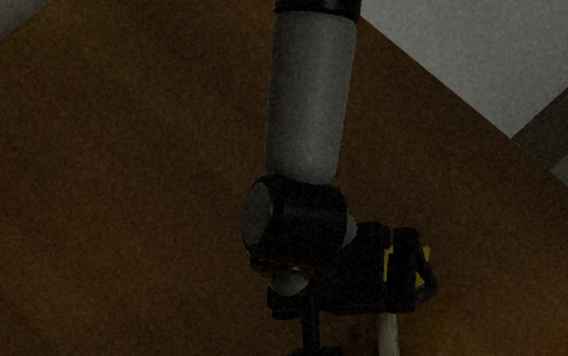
what depth is the spot at pixel (339, 133) at
Answer in meters. Digits only.
Answer: 1.96
Quick one: depth of the spot at pixel (239, 66) (meters)? Digits only.
Answer: 2.41
What's the depth of the spot at pixel (77, 275) in this frame (meters)? Digits only.
Answer: 2.33
